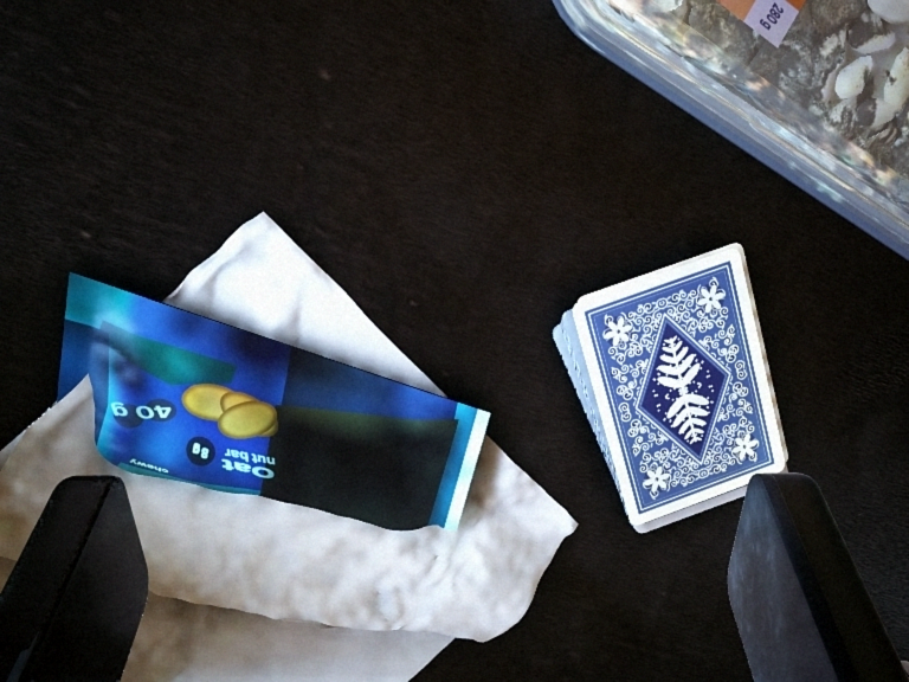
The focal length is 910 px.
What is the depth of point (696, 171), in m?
0.327
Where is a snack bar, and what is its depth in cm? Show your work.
Location: (275, 409)
Edges: (61, 359), (466, 494)
Size in pixels = √((466 - 61)² + (494 - 359)²) = 427 px
Real size ≈ 14.3 cm
Depth = focal length · real size / size in pixels = 910 · 14.3 / 427 = 30.5 cm
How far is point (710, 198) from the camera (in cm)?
33.0
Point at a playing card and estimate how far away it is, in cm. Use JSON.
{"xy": [780, 435], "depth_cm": 34.2}
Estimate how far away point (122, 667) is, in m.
0.111
